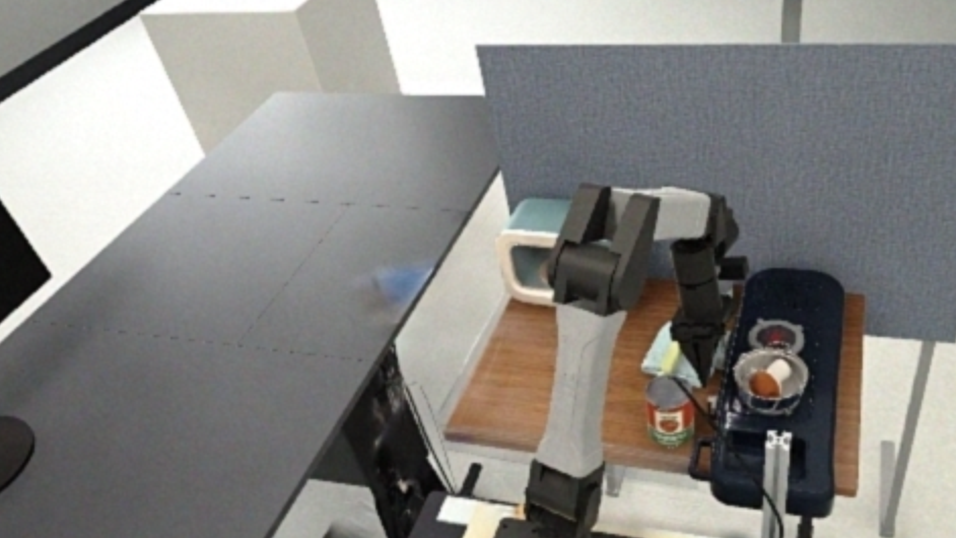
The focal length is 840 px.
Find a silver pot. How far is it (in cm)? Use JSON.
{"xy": [770, 356], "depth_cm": 119.9}
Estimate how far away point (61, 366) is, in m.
1.412
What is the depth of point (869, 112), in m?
1.176
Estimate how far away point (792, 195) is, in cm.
129.8
